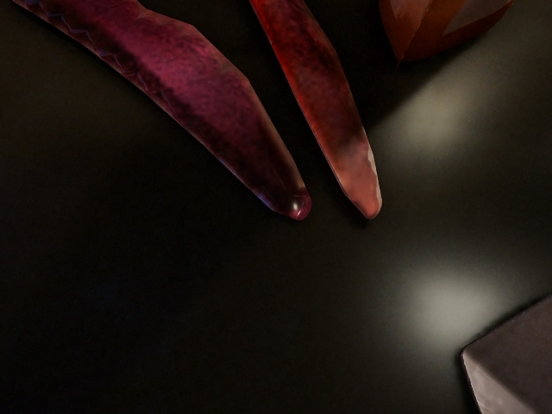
The camera sees point x=18, y=207 at a depth of 8.5 cm.
Seen from the camera, point x=418, y=378 lies at a depth of 6.5 cm.
The distance from point x=123, y=274 to point x=33, y=162 is 4.9 cm.
The scene depth at point x=421, y=73 is 8.9 cm.
Along the camera's viewing axis, point x=14, y=395 is 7.2 cm out.
The image puts point x=33, y=162 at a depth of 8.9 cm.
